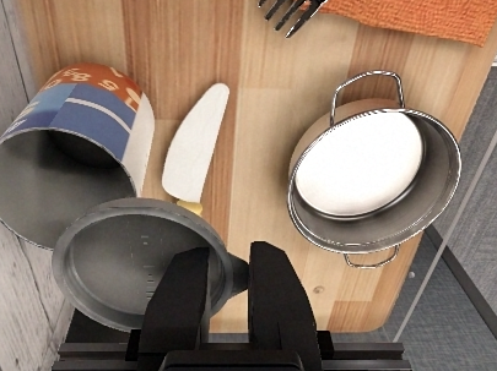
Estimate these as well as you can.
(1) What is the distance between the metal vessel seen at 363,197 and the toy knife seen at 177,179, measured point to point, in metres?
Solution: 0.122
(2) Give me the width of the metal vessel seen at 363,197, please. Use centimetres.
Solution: 9.5
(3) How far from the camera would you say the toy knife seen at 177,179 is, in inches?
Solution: 10.1
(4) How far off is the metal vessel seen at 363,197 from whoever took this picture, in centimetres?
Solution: 27.9
